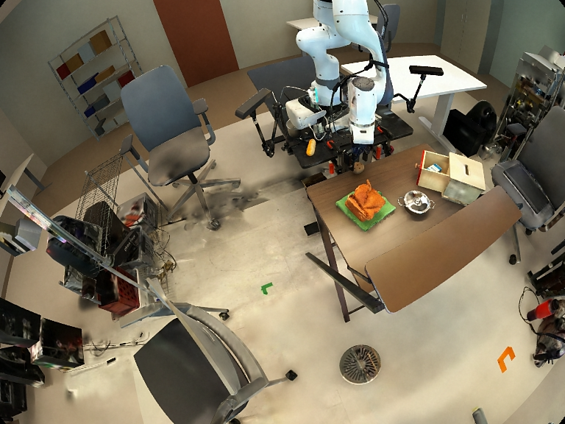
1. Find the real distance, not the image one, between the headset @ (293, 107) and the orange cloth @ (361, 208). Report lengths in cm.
~52.7 centimeters
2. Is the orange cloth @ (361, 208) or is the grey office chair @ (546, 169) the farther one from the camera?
the grey office chair
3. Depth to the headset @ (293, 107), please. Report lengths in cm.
~95.8 centimeters
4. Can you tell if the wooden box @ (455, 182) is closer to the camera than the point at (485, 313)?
yes
